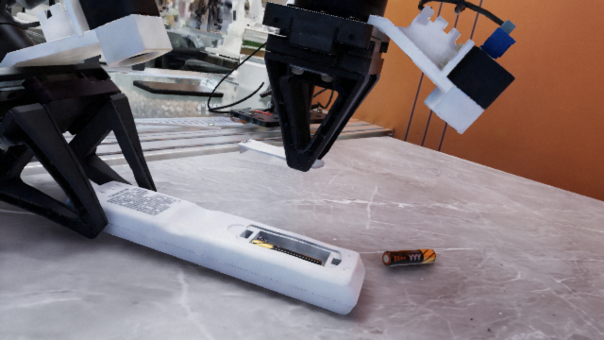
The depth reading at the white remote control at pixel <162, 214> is 11 in.
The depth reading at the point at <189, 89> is 35 in.
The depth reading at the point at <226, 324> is 9 in.
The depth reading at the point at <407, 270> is 13 in.
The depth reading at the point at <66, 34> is 11 in.
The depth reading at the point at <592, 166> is 30 in.
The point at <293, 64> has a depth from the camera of 11 in.
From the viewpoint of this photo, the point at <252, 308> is 10 in away.
